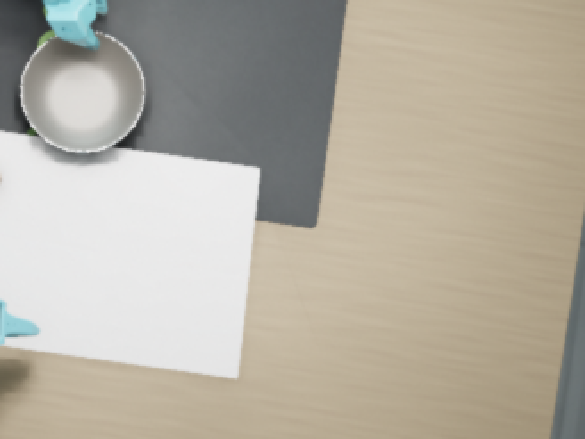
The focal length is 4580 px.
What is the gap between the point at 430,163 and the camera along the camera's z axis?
4527mm

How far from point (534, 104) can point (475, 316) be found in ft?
0.724

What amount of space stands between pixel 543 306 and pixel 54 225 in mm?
487

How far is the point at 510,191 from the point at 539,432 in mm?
240

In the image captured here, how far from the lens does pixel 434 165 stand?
14.853ft

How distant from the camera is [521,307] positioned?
4510 millimetres

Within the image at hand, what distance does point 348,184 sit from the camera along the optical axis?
4.520m

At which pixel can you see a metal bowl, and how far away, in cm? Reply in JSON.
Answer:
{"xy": [59, 109], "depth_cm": 451.3}

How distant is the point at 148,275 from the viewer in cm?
449.4

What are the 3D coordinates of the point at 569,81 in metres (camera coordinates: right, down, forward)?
(0.275, -0.137, 4.547)

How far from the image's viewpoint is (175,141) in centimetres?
451.6

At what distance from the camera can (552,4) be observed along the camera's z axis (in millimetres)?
4558

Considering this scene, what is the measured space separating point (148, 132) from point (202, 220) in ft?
0.334

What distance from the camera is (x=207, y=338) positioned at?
14.723 feet

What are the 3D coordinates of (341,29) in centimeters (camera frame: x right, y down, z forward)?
(4.9, -18.8, 454.2)
